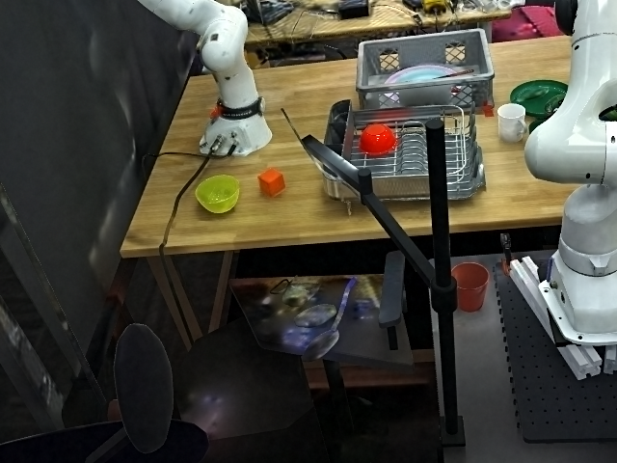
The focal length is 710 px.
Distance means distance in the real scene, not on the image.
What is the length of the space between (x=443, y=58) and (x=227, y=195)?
0.864 metres

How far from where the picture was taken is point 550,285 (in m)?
1.410

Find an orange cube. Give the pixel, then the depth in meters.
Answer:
[273, 188], 1.940 meters

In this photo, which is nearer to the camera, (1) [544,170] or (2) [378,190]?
(1) [544,170]

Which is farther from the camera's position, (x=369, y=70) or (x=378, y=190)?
(x=369, y=70)

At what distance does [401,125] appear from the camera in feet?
6.554

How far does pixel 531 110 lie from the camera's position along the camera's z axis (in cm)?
205.9

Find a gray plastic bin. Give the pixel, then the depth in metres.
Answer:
(369, 59), 2.317 metres

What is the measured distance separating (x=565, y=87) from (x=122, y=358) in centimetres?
149.7

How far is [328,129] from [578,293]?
813mm

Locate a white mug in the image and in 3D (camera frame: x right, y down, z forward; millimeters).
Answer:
(509,122), at (544, -294, 1919)

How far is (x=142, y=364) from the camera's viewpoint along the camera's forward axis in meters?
1.403

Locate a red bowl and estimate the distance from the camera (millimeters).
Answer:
(378, 138), 1917 millimeters

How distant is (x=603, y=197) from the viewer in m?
1.256

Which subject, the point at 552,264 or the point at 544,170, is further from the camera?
the point at 552,264

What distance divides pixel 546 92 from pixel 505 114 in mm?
204

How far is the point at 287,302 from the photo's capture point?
73.46 inches

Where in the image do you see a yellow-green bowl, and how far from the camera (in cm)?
(225, 187), 198.4 cm

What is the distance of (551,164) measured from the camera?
1.212 metres

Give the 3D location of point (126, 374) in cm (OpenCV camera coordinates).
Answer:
(-34.8, 27.4, 135.7)

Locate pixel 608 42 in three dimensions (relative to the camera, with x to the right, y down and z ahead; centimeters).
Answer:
(50.9, -32.0, 120.3)

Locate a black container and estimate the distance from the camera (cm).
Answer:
(339,126), 189.5 cm

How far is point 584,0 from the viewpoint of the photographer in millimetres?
1251
